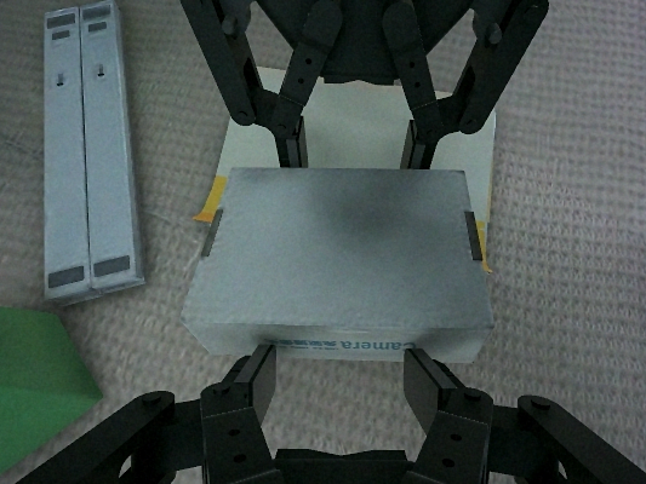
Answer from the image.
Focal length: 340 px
Estimate the camera's range to the folded long grey stand at pixel (95,85). No need to be exact. Reply in plain English. Answer: From the viewpoint of this photo, the folded long grey stand at pixel (95,85) is 28 cm away.
Could you estimate how far the white cardboard box at pixel (312,272) is from the camera? No need to be exact. Reply in plain English. Answer: Relative to the camera, the white cardboard box at pixel (312,272) sits at a depth of 15 cm.
How far from the camera would you say the surface at (400,269) is? No need to be exact. Reply in plain English. Answer: Judging by eye, the surface at (400,269) is 15 cm from the camera.
distance camera the surface at (316,220)
No need to be exact. Reply in plain English. Answer: From the lens, the surface at (316,220) is about 17 cm away.
distance from camera to the surface at (524,478)? No need to be exact. Reply in plain English. Answer: The surface at (524,478) appears at a camera distance of 9 cm.
Which is nearer to us in this shot, the surface at (12,392) or the surface at (236,403)? Reply in plain English. Answer: Between the surface at (236,403) and the surface at (12,392), the nearer to the camera turns out to be the surface at (236,403).
Given 10 cm, is the surface at (40,410) nearer the camera than that? Write 1 for yes and 0 for no. Answer: 0
how far apart the surface at (400,269) and the folded long grey stand at pixel (95,85)
No need to be exact. Reply in plain English. Answer: In the real scene, the surface at (400,269) and the folded long grey stand at pixel (95,85) are separated by 29 cm, point to point.
